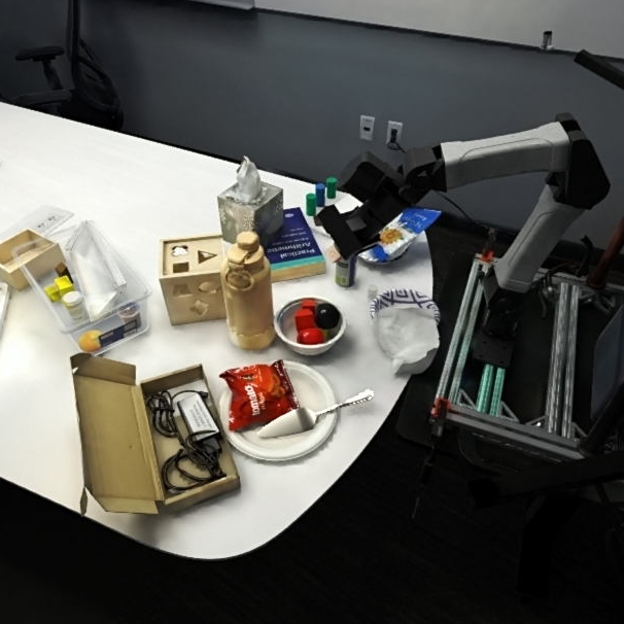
**Which is closer: the point at x=424, y=122, the point at x=338, y=619?
A. the point at x=338, y=619
B. the point at x=424, y=122**
A

**Nearer to camera: the chair at x=57, y=102, or the cardboard box at x=119, y=452?
A. the chair
B. the cardboard box**
B

**How far away does the wooden shape sorter cube at x=200, y=292 sit from the point where this was shot?
A. 1.095 metres
B. 0.596 metres**
A

**By what amount is the point at x=389, y=33 deeper than the black power cable at x=209, y=445?
A. 1.935 metres
B. 1.323 metres
C. 4.136 metres
D. 2.829 metres**
B

**In this picture, how far from the camera is the point at x=533, y=493?
A. 0.542 metres
B. 0.923 metres
C. 1.573 metres**
A

**How far off is the point at x=338, y=170 from whoever took this picture?
A. 2.795 metres
B. 5.587 metres
C. 11.168 metres**
A

